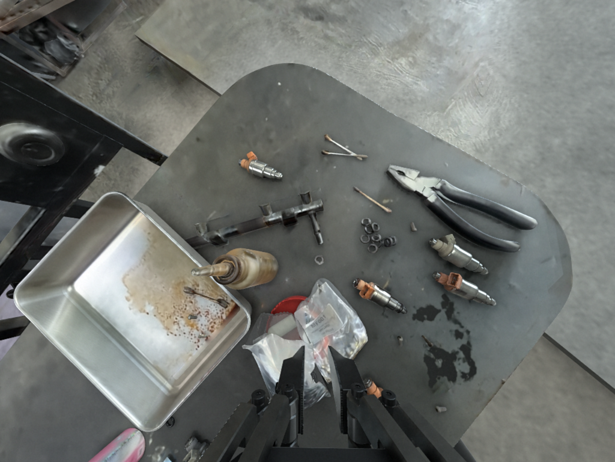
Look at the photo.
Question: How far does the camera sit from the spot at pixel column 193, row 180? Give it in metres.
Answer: Approximately 0.333 meters

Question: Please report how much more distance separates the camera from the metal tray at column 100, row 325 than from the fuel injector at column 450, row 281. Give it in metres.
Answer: Approximately 0.048 meters

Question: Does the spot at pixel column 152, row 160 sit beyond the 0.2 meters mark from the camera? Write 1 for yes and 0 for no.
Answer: 1

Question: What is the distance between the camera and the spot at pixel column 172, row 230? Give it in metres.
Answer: Approximately 0.285 meters

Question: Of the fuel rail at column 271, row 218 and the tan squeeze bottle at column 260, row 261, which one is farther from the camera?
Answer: The fuel rail

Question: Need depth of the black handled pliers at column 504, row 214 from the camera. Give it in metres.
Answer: Approximately 0.246 meters

